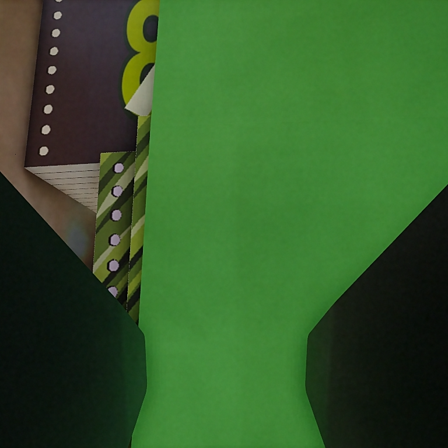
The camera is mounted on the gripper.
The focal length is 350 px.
State the lateral offset of pixel x=350, y=6 with respect to the gripper tips. Report lengths in meters. -> Maybe 0.039 meters to the right.
What's the spacing between the jaw tips and the notebook at pixel x=77, y=172 in meters? -> The gap is 0.084 meters.
From the wrist cam's point of view, where is pixel x=72, y=129 relative to the gripper's aim, horizontally and vertically in meters? -> That's 0.050 meters to the left and 0.046 meters up.
If the gripper were to line up with pixel x=94, y=157, would it shift left or right? -> Going by the photo, left.
Estimate how far from the lens pixel x=350, y=6 is. Report lengths in meters. -> I'd say 0.111 meters.
Along the viewing direction, how far away is pixel x=94, y=157 in meters? -> About 0.113 meters.
